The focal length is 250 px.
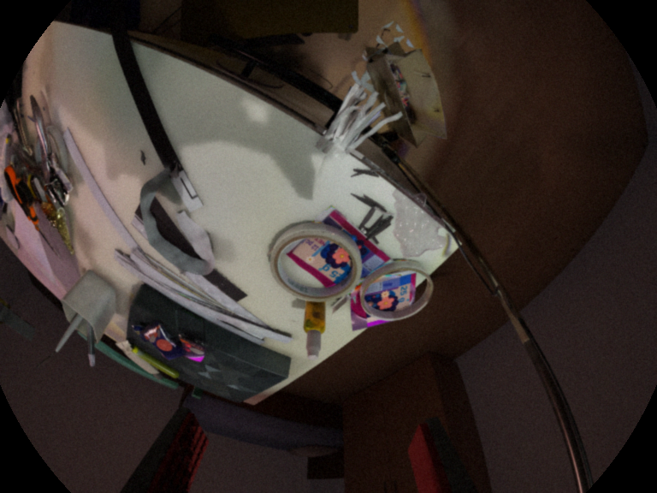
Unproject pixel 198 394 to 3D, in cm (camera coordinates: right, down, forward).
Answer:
(-31.0, 35.1, 45.3)

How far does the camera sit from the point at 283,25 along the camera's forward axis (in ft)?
1.456

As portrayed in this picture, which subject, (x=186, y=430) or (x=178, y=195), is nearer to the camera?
(x=186, y=430)

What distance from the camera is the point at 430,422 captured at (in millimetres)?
67

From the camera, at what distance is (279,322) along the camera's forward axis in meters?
0.317

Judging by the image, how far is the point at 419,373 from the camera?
5.269 feet

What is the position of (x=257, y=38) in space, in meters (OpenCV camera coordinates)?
(-0.221, -0.650, 0.553)

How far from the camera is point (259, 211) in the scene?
0.226 metres

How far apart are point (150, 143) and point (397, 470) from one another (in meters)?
2.081

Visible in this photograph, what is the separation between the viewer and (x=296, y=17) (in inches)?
17.01

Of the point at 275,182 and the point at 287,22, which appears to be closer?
the point at 275,182

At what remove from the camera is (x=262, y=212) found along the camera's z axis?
0.226 m

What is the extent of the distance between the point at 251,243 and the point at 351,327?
0.576 feet

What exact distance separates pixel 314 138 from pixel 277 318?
0.230 meters

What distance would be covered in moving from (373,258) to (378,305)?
7.8 cm

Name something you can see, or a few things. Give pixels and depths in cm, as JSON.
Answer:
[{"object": "paper bag", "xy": [424, 101], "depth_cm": 62.2}, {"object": "white tape roll", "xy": [372, 278], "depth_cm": 25.3}, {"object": "long pale strip", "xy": [116, 220], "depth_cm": 22.4}, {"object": "long black strip", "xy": [132, 67], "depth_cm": 13.3}, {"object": "candy packets", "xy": [171, 353], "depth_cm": 28.2}, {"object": "holder cup", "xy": [97, 298], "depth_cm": 25.9}]

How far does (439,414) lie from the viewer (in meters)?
1.253

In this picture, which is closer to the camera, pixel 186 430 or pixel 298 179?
pixel 186 430
